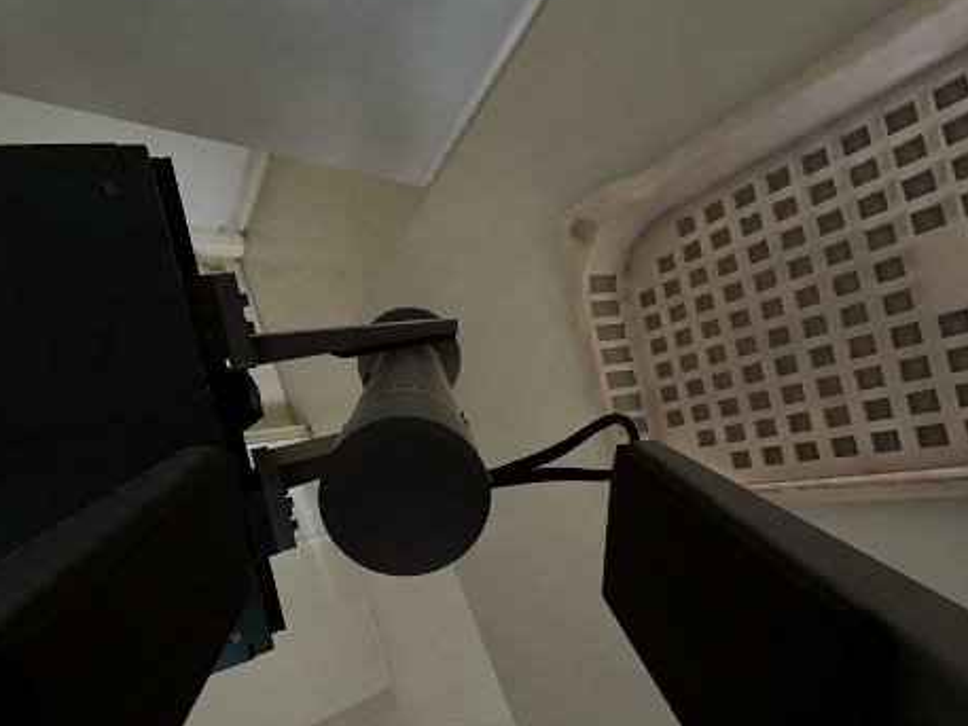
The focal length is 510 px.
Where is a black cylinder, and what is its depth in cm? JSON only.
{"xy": [407, 466], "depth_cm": 7.8}
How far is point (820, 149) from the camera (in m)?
0.22
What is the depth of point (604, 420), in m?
0.16
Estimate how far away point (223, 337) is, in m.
0.14
